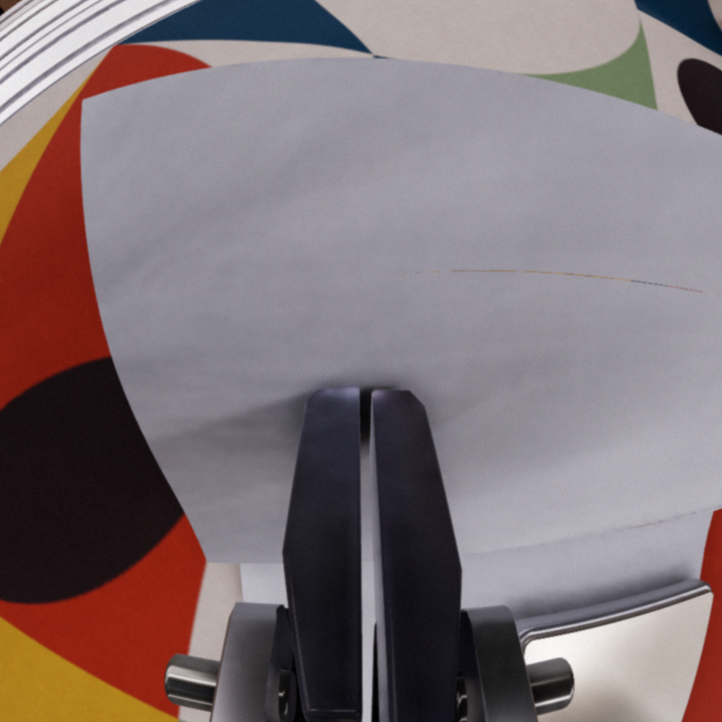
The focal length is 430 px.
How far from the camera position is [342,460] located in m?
0.059

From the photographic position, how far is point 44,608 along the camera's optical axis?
14.0 cm

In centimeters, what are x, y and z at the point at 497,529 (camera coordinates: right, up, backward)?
(3.9, -4.7, -11.2)

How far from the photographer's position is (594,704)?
0.398 feet

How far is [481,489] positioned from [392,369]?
0.154ft

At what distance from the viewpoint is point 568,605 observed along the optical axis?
145 millimetres

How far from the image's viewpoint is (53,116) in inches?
7.13

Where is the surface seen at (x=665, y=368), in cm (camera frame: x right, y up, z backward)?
(7.2, -0.1, -8.5)

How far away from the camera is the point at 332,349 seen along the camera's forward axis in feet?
0.238

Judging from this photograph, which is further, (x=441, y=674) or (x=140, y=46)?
(x=140, y=46)

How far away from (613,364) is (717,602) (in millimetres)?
187

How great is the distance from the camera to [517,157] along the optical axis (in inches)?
2.35

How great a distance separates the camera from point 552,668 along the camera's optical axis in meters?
0.035

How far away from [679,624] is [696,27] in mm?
412

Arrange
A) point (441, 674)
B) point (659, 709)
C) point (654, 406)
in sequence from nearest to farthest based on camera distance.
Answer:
1. point (441, 674)
2. point (654, 406)
3. point (659, 709)

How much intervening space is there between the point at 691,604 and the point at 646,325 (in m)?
0.148

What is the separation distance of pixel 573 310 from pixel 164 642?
18.8 centimetres

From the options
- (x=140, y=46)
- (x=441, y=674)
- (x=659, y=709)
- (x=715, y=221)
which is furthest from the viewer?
(x=140, y=46)

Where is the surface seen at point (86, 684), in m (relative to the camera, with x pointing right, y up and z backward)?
(-0.130, -0.152, -0.135)

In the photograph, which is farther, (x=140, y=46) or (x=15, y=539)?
(x=140, y=46)

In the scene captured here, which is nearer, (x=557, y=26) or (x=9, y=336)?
(x=9, y=336)

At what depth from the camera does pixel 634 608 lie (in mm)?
132

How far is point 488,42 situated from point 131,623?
338 millimetres
